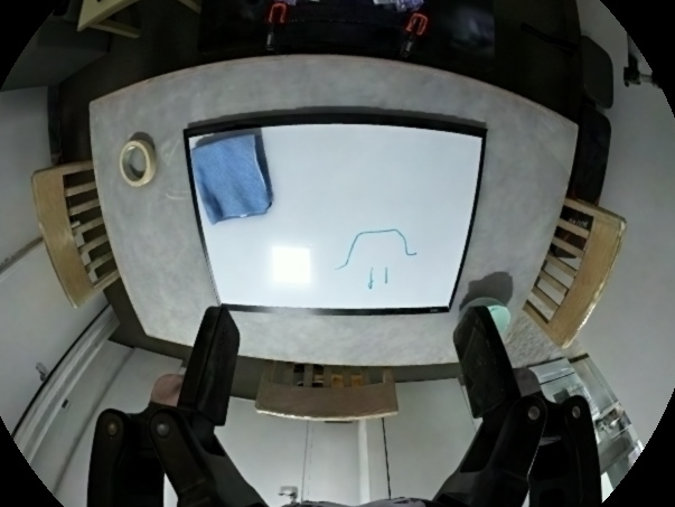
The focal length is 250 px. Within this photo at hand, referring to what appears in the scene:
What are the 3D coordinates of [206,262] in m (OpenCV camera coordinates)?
(-0.295, 0.020, 0.522)

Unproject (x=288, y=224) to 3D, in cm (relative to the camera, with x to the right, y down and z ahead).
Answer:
(-9.5, -5.6, 48.1)

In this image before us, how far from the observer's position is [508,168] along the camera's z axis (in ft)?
1.42

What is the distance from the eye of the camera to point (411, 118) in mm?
384

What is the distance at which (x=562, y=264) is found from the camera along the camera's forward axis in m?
0.55

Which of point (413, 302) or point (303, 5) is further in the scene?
point (413, 302)

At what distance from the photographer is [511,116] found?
14.99 inches

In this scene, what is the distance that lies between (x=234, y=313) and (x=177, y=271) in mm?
186

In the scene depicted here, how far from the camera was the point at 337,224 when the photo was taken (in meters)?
0.48

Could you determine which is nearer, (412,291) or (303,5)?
(303,5)

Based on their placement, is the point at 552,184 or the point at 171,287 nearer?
the point at 552,184

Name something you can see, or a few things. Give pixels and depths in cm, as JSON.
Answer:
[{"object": "blue towel", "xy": [234, 176], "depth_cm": 42.2}, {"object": "white board", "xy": [331, 218], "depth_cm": 47.6}, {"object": "chair", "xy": [363, 396], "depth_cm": 67.3}]

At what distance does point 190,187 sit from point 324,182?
271 millimetres

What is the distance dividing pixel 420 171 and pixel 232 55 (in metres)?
1.13

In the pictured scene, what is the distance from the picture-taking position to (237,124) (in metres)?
0.39

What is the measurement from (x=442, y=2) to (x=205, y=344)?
0.62m

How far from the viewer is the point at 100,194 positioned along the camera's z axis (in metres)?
0.45

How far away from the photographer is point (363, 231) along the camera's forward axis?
48.8 cm
